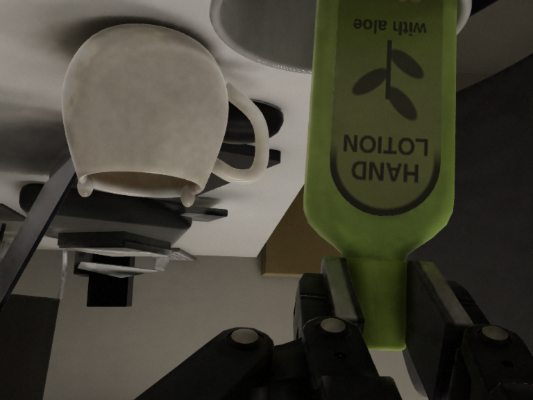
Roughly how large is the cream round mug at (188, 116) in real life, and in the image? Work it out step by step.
True size ≈ 15.0 cm
Edge pixels: (61, 105), (267, 124)
Apparent size = √((267 - 61)² + (124 - 105)²) = 207 px
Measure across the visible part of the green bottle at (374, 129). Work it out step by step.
True size ≈ 4.1 cm
Edge pixels: (308, 128), (455, 131)
Apparent size = √((455 - 308)² + (131 - 128)²) = 147 px
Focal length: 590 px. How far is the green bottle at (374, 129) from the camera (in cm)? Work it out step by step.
Distance = focal length · true size / apparent size = 590 · 4.1 / 147 = 16.5 cm
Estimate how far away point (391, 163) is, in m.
0.163
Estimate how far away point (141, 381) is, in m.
1.913
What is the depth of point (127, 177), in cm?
45.0
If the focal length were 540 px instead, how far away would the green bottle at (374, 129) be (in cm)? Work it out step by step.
Distance = focal length · true size / apparent size = 540 · 4.1 / 147 = 15.1 cm
